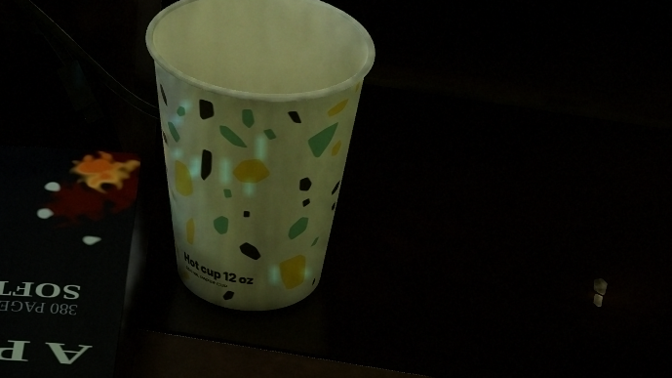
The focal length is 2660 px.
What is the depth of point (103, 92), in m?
1.214
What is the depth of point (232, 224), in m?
1.058
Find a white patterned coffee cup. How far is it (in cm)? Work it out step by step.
Position in the image: (230, 51)
Opposite edges: (164, 161), (350, 135)
Apparent size = √((350 - 164)² + (161 - 135)²) = 188 px
Real size ≈ 7.6 cm
Depth = focal length × real size / apparent size = 2660 × 7.6 / 188 = 107.5 cm
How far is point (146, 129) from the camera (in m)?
1.151
